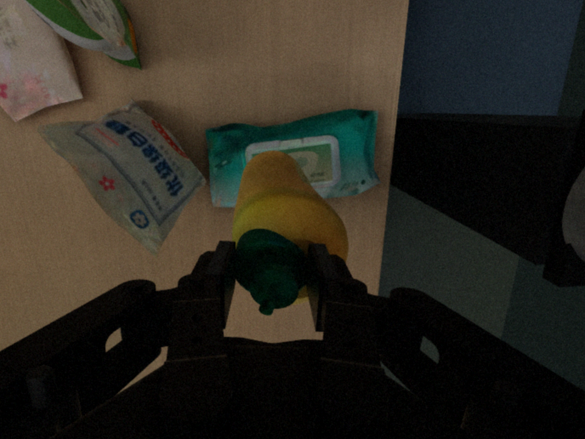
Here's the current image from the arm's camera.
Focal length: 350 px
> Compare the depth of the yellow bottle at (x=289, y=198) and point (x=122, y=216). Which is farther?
Point (x=122, y=216).
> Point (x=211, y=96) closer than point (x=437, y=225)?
Yes.
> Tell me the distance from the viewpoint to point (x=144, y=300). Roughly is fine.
10cm.
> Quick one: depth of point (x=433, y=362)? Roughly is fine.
11cm.
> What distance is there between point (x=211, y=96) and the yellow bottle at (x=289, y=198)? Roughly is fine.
32cm.
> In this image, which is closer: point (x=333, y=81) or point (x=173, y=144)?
Point (x=173, y=144).
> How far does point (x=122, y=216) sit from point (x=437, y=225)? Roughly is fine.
121cm.
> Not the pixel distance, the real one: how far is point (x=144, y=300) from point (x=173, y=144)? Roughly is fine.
29cm.
